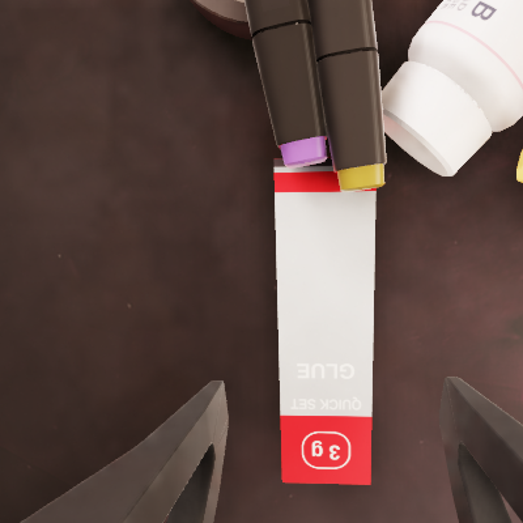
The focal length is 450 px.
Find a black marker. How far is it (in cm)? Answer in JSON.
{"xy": [345, 115], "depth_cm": 10.1}
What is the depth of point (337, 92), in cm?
10.0
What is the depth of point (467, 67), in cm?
10.1
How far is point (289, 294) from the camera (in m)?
0.122
